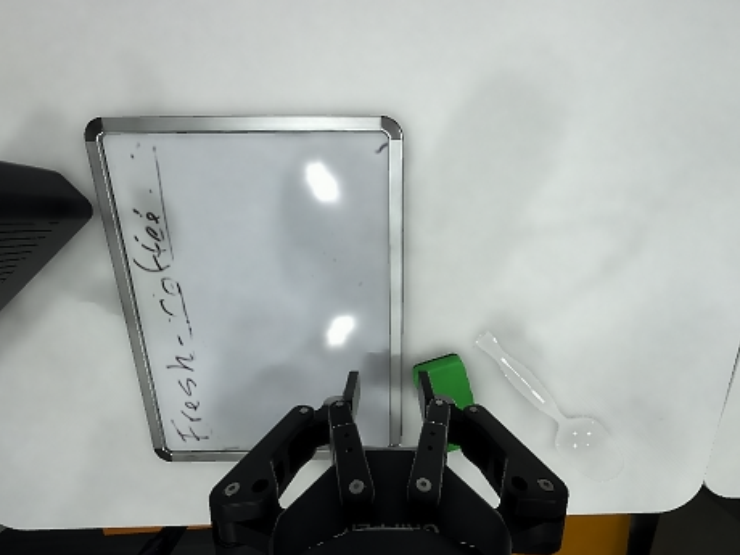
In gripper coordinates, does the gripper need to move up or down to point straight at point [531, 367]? down
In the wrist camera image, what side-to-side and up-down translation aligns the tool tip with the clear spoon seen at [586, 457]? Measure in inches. right by 9.0, down by 5.6
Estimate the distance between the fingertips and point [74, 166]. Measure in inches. 14.1
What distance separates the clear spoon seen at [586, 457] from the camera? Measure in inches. 12.0
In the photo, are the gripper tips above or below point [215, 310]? Below
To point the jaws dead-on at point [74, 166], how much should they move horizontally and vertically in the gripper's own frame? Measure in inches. left by 11.8, up by 6.9
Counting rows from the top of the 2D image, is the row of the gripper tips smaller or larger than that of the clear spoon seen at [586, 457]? Smaller
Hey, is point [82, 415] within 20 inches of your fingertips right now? Yes
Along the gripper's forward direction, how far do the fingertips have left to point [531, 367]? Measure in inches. 3.7
